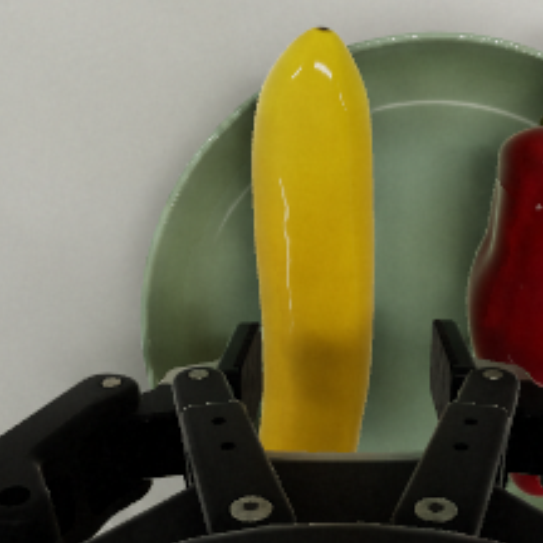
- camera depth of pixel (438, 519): 8 cm.
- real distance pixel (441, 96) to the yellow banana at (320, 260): 7 cm.
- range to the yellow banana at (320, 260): 19 cm.
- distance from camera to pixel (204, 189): 21 cm.
